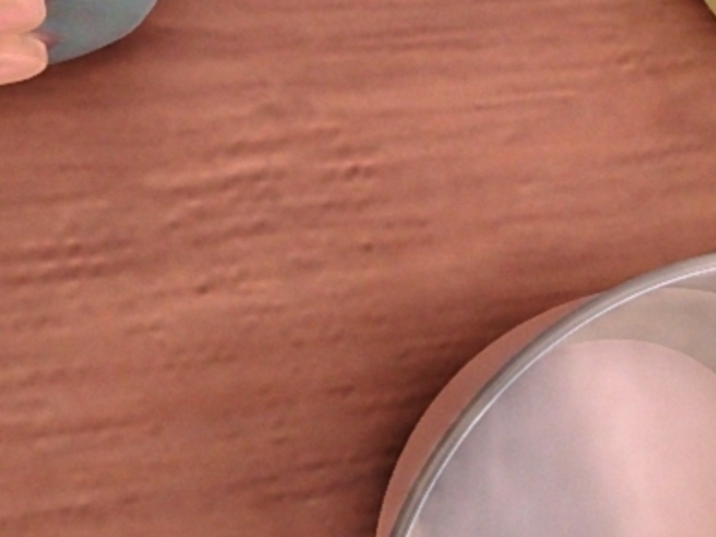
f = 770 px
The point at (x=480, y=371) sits twelve centimetres from the camera.
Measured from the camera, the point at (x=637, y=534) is sixteen centimetres away.
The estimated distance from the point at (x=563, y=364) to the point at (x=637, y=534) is four centimetres.
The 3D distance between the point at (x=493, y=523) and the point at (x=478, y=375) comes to five centimetres.
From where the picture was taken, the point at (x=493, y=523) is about fifteen centimetres away.
